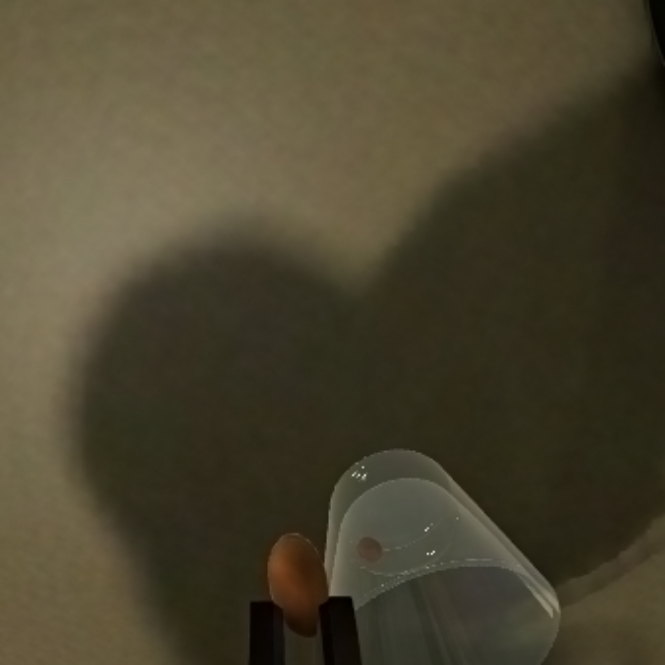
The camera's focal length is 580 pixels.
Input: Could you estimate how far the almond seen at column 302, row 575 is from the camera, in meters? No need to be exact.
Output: 0.10 m.
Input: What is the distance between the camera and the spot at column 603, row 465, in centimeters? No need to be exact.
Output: 24 cm.
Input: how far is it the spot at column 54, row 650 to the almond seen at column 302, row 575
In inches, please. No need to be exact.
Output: 9 in.
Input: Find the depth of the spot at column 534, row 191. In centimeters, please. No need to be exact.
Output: 20 cm.
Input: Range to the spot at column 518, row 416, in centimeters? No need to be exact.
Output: 22 cm.
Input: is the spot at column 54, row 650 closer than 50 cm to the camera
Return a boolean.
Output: True
